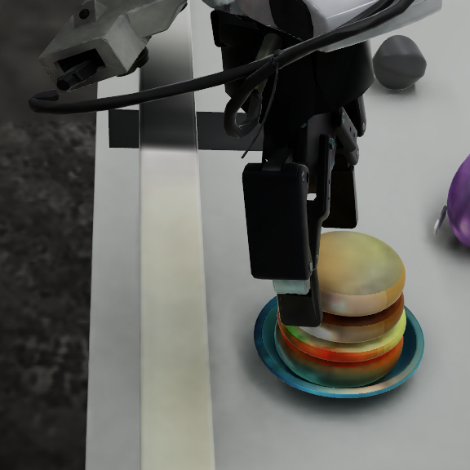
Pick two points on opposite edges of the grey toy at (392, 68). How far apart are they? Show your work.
Real span ≈ 3.7 cm
Endpoints: (379, 82), (416, 45)
Span in the image = sqrt((416 - 379)^2 + (82 - 45)^2) = 52 px
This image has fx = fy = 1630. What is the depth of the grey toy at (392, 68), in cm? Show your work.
Distance from the camera = focal length * real span / span in the image = 1630 * 3.7 / 52 = 116.0 cm
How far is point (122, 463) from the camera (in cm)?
82.1
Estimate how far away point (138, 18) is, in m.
0.759
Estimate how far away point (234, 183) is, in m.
1.033
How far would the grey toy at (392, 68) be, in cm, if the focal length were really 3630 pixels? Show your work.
Distance from the camera = focal length * real span / span in the image = 3630 * 3.7 / 52 = 258.3 cm
